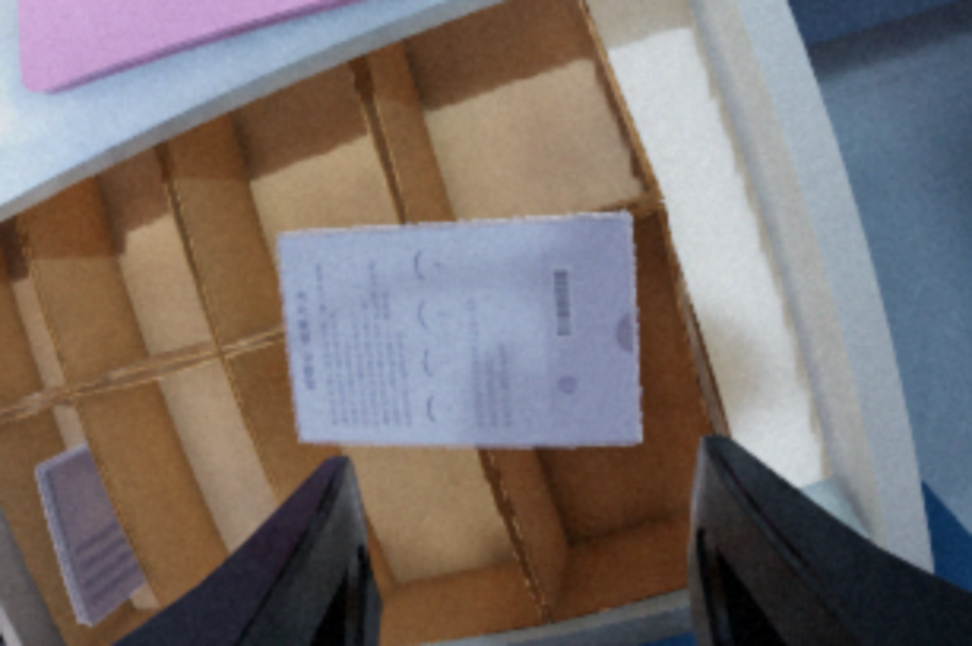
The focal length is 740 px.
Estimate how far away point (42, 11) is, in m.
0.25
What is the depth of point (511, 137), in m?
0.39
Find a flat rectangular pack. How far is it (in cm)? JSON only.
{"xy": [391, 375], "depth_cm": 31.4}
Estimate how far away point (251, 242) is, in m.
0.40
